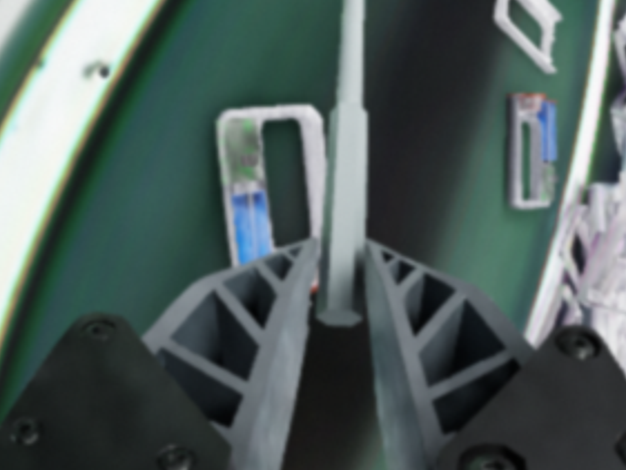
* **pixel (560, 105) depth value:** 46.4 centimeters
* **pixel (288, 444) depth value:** 30.5 centimeters
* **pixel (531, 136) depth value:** 42.9 centimeters
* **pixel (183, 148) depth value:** 25.0 centimeters
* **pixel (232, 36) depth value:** 25.7 centimeters
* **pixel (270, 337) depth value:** 6.8 centimeters
